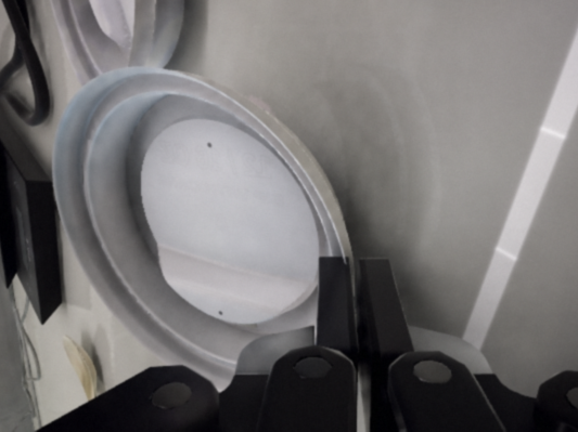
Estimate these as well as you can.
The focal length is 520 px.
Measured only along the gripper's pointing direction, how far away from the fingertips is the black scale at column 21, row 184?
8.3 in.

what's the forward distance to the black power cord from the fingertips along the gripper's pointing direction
7.8 in from the fingertips.

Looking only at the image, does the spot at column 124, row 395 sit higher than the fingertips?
No.

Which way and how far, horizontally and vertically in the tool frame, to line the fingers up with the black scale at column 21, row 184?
To center the black scale at column 21, row 184 on the tool axis, the gripper moves 7.6 in to the left and 1.4 in down.

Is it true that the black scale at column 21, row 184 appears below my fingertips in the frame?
No.

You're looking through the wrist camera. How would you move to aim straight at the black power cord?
It needs 6.6 in to the left and 1.7 in up.

